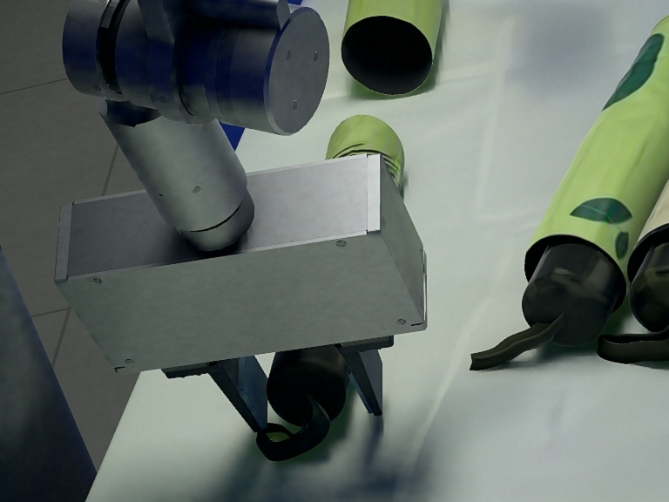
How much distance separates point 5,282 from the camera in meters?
1.336

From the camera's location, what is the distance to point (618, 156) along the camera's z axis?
4.287 feet

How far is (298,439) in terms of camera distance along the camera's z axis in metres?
1.252

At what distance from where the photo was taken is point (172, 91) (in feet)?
3.276

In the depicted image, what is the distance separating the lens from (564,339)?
1258 mm

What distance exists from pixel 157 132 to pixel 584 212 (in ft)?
0.967

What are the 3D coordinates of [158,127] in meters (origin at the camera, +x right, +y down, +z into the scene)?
(-0.073, -0.051, 1.055)

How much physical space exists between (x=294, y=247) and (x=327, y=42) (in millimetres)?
137

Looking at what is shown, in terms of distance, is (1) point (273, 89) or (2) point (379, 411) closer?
(1) point (273, 89)

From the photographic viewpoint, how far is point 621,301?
50.32 inches

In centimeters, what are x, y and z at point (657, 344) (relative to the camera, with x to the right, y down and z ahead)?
(15.5, 4.5, 123.0)

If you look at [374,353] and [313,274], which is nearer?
[313,274]

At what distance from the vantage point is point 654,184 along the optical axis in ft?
4.295

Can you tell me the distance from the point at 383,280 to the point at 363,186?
0.045 metres

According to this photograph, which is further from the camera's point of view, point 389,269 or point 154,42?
point 389,269

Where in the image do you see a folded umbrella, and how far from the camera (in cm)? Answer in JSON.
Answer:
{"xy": [581, 302], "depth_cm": 124.1}

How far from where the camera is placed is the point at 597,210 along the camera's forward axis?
1.277 meters

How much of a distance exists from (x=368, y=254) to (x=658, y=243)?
0.185 metres
